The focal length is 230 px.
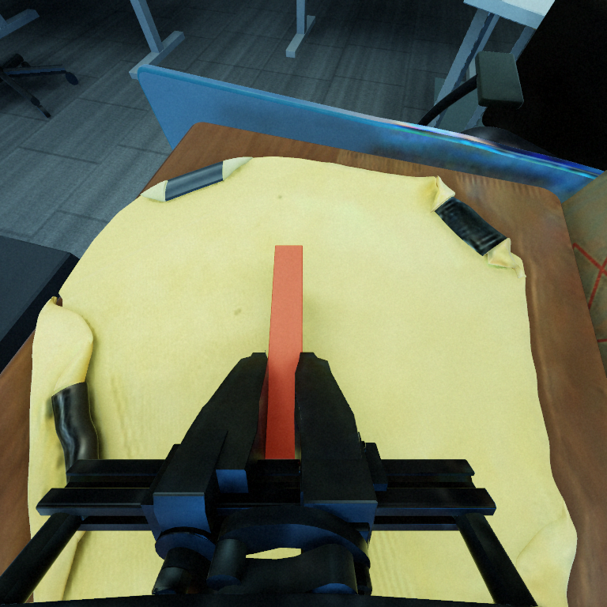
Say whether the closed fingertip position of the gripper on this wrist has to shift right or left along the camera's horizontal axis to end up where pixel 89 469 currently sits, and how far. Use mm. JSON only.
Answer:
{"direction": "left", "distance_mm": 45}

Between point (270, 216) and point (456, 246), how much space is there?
0.14 metres

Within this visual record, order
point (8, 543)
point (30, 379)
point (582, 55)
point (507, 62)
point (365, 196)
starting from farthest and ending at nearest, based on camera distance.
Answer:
point (582, 55), point (507, 62), point (365, 196), point (30, 379), point (8, 543)

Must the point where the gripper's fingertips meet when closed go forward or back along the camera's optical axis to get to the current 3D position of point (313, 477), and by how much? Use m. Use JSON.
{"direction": "back", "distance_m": 0.049}

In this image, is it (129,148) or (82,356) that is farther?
(129,148)

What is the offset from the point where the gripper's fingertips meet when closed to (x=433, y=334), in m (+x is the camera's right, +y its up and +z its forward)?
(0.086, 0.011, 0.044)

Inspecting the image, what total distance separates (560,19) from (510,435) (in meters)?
0.90

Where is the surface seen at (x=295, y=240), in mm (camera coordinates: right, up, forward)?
(-6, 45, 166)

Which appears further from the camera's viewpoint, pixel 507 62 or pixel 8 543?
pixel 507 62

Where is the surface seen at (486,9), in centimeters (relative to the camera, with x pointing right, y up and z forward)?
(49.2, 79.0, 62.2)

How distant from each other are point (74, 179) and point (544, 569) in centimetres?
180.0

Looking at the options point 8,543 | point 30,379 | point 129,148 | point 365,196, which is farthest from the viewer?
point 129,148

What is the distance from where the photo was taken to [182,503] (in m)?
0.04

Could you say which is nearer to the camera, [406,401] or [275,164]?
[406,401]

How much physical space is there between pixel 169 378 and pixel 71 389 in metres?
0.04

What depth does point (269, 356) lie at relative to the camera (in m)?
0.09

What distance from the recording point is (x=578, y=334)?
143 mm

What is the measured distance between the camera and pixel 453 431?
119 millimetres

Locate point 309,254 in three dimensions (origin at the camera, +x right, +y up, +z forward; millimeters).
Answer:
(4, 35, 162)

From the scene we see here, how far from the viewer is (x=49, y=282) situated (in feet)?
0.74

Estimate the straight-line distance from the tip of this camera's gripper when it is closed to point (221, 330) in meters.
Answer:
0.06

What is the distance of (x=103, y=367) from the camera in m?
0.13

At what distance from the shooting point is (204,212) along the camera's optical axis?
0.17 meters

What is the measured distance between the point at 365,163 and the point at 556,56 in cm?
75.6

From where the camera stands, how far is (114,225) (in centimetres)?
16.7

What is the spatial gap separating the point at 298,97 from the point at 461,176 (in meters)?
1.79

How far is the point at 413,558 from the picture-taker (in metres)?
0.10
